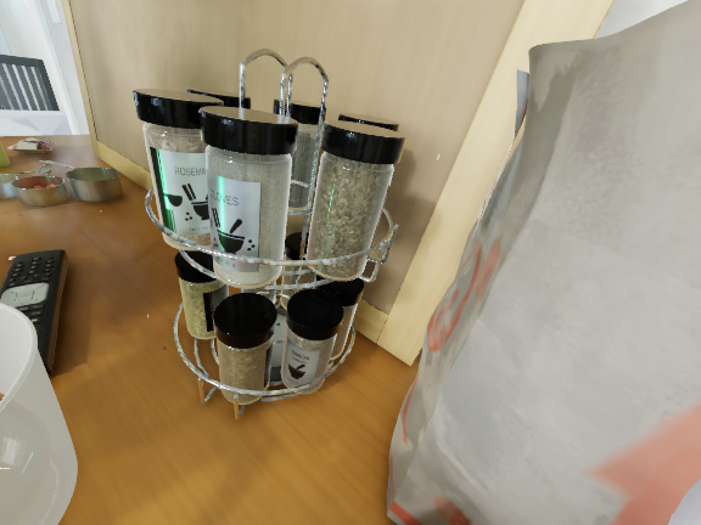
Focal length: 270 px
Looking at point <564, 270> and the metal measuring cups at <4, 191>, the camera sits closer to point <564, 270>.
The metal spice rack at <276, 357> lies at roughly 27.2 centimetres from the camera.
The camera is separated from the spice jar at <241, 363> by 18.7 centimetres.
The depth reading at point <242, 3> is 28.6 centimetres.
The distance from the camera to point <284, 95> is 14.1 centimetres.
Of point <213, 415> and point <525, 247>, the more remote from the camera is point <213, 415>.
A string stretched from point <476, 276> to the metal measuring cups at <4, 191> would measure 71.8 centimetres.
